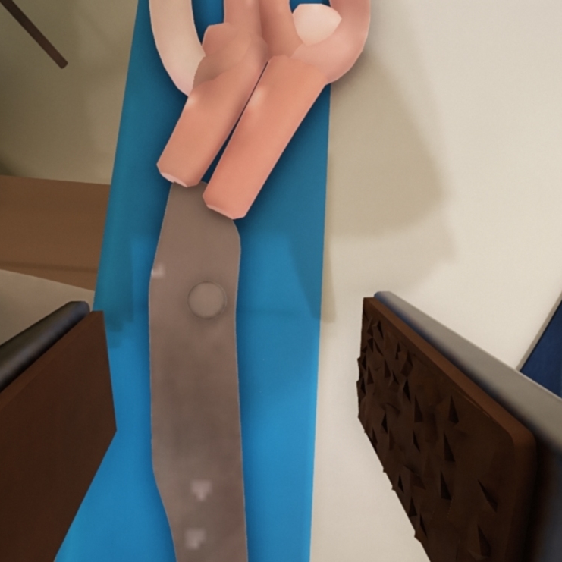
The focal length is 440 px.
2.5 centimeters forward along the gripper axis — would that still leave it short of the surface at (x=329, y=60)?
yes
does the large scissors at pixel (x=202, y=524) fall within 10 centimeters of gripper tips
yes
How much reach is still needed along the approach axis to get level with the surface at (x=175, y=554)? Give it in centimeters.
~0.7 centimeters
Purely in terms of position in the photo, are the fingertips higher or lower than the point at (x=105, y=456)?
higher
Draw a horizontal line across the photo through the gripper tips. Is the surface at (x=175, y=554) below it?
yes
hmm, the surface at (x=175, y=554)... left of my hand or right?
left
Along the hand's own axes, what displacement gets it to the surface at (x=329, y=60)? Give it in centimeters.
2.7 centimeters to the right, 6.6 centimeters up, 5.5 centimeters forward
